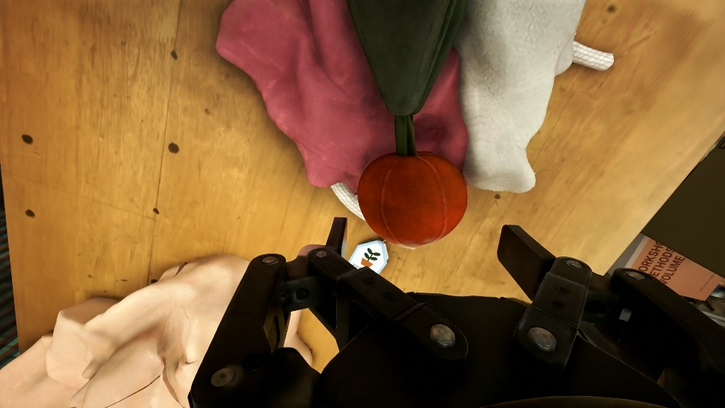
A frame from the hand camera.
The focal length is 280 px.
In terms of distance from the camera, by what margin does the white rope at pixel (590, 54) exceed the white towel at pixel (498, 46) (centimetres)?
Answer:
5.1 cm
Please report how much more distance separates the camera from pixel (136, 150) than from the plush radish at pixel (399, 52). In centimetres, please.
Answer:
9.6 cm
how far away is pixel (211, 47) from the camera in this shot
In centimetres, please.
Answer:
22.7 cm
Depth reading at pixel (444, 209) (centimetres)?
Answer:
18.8 cm
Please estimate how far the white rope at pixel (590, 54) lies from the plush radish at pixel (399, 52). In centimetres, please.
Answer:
15.9 cm
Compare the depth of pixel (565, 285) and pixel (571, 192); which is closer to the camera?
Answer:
Pixel (565, 285)
